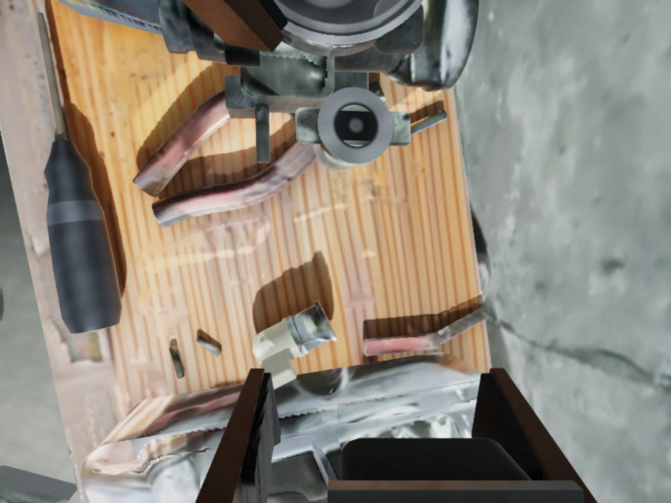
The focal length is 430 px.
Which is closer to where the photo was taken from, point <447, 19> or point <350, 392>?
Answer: Point <447, 19>
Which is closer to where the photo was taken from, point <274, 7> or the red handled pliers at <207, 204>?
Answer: Point <274, 7>
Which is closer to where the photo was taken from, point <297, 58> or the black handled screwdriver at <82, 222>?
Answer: Point <297, 58>
